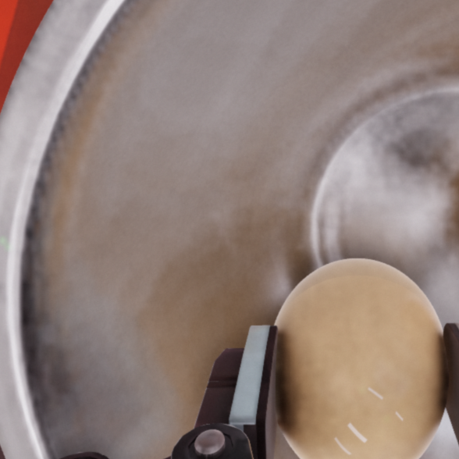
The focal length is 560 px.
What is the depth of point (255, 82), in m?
0.133
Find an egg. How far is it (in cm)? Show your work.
Pixel: (366, 339)
Edge pixels: (275, 372), (448, 369)
Span in the image = √((448 - 275)² + (372 - 369)²) = 173 px
True span ≈ 3.9 cm
Depth = focal length × true span / span in the image = 560 × 3.9 / 173 = 12.6 cm
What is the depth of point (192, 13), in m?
0.095
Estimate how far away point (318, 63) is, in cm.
14.2
